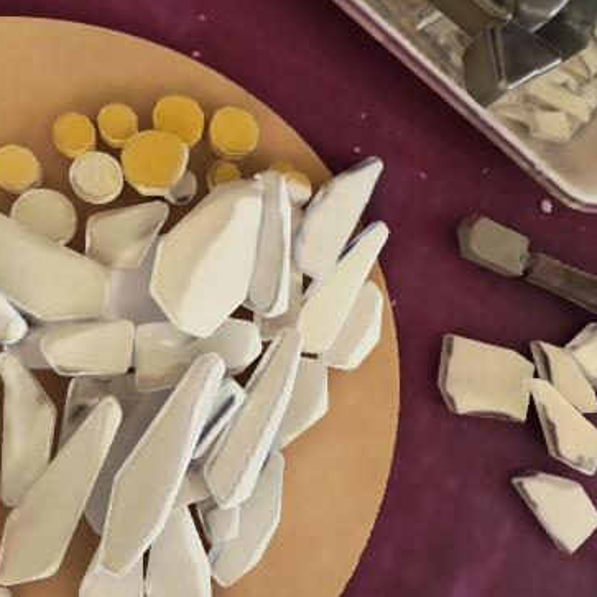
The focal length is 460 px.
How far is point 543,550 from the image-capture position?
7.03 inches

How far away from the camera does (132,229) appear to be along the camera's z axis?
0.122 metres

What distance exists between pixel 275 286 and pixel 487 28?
0.108 m

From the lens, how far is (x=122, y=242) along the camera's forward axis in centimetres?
12.1

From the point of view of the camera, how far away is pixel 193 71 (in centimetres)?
13.7

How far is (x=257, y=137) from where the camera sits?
0.138 metres

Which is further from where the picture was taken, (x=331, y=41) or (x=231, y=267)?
(x=331, y=41)

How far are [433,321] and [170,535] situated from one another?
0.106 meters

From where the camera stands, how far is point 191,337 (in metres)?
0.121

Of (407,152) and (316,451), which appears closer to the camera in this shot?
(316,451)

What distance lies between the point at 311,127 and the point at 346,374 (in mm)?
83

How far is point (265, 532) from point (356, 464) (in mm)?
34

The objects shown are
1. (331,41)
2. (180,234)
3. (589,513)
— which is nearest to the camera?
(180,234)

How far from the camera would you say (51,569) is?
10.8cm

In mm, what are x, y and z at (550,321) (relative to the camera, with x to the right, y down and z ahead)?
(95, 8, 185)

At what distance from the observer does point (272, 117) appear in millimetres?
145

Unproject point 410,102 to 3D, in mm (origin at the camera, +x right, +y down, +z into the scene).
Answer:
(41, -72, 168)
